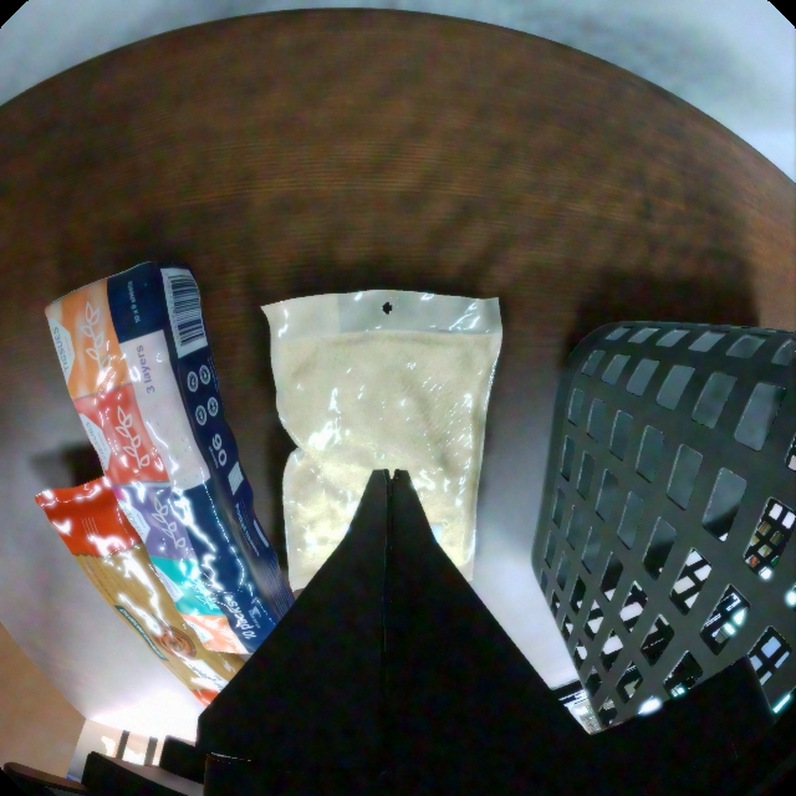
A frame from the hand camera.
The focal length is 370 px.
### Along the gripper's pointing direction, how far is the fingertip plane from the surface at (42, 419)?
(a) 12.4 centimeters (b) 7.8 centimeters
b

### Along the gripper's pointing direction, how far is the fingertip plane from the surface at (516, 127)?
(a) 4.6 centimeters (b) 11.8 centimeters (c) 7.4 centimeters (d) 19.0 centimeters
d

### Along the gripper's pointing direction, how far is the fingertip plane from the surface at (284, 55)?
(a) 17.7 centimeters (b) 1.8 centimeters (c) 3.9 centimeters (d) 8.3 centimeters
a

### How far is the surface at (516, 127) laterally from where the fingertips are?
(a) 7.8 centimeters to the right (b) 7.8 centimeters to the left
a

### How far should you strafe to line up with the surface at (284, 55)?
(a) 7.2 centimeters to the left (b) 7.2 centimeters to the right
a

### sideways offset the surface at (42, 419) vs gripper
(a) 26.8 centimeters to the right (b) 26.8 centimeters to the left
b

